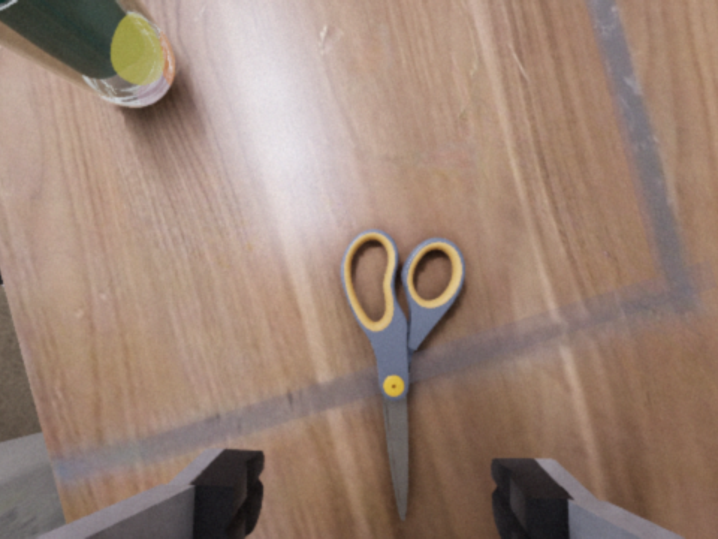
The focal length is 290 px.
The distance between the lens and the scissors @ 397,334 is 8in.
A straight line from the scissors @ 397,334 to pixel 145,301 would be 7in long.
Pixel 521,262 is at a depth of 8in.
From the camera's viewpoint, the farther of pixel 2,385 and pixel 494,399 is pixel 2,385.
In the real scene, pixel 494,399 and pixel 255,184 are separated by 9in, point to point.
The photo places pixel 624,214 at a depth of 8in.
The distance between the camera and pixel 44,78 comes out to 8in.
Pixel 2,385 and pixel 624,214 sit about 73in from each other.
